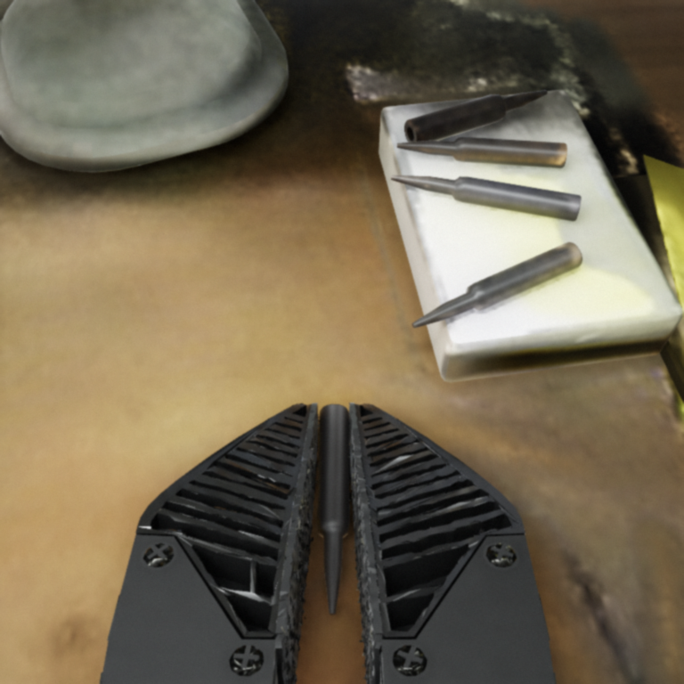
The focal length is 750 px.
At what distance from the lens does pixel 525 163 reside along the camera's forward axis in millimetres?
200

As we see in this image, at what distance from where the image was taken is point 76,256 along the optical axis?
0.671ft

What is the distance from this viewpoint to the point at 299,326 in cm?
19.1

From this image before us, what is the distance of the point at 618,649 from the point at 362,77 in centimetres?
18.8

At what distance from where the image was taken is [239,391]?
0.180 meters

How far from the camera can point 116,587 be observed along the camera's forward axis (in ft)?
0.500

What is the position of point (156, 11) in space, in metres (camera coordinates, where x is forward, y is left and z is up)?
(0.222, 0.055, 0.098)

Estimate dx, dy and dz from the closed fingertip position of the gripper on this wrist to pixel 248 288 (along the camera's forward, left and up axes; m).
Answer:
(0.027, 0.023, 0.031)

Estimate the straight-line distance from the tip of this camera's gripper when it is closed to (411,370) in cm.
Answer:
2.5

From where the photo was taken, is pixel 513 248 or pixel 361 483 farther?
pixel 513 248

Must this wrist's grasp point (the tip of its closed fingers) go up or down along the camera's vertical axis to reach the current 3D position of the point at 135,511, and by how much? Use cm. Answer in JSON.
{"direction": "down", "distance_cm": 2.0}

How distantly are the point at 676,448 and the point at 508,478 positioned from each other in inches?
1.57

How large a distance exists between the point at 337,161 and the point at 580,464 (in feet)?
0.377

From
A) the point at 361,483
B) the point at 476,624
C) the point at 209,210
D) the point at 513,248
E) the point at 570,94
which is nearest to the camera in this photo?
the point at 476,624

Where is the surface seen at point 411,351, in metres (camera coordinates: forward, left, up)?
(0.187, -0.017, -0.002)

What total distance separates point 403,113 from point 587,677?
0.496 ft

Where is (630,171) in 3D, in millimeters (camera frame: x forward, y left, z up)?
(225, -86, 51)

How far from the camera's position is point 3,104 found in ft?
0.742

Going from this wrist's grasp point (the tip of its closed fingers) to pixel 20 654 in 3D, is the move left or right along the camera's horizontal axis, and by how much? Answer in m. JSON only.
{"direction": "left", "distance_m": 0.060}

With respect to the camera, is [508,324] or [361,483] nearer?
[361,483]

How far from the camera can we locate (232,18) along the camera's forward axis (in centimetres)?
23.2

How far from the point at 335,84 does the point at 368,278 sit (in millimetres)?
85

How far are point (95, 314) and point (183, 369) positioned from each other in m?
0.030

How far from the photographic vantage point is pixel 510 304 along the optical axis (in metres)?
0.175

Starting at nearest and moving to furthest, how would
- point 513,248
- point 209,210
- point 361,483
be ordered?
point 361,483 < point 513,248 < point 209,210

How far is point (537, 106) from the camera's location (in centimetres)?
21.7
